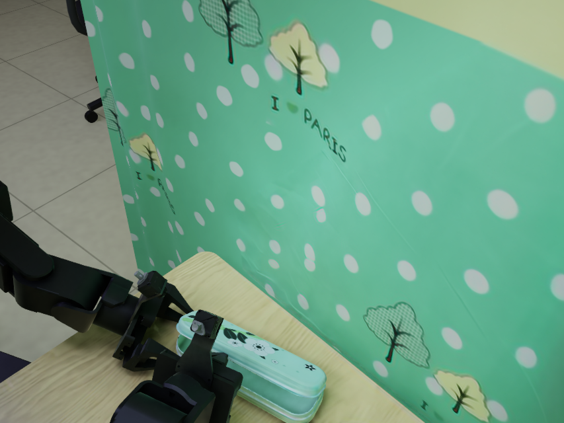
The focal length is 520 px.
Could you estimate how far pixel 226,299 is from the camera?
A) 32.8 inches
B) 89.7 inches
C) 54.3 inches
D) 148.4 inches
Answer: A
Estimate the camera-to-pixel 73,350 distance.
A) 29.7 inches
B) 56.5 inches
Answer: A
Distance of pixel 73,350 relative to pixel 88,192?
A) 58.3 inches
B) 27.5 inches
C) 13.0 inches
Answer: A
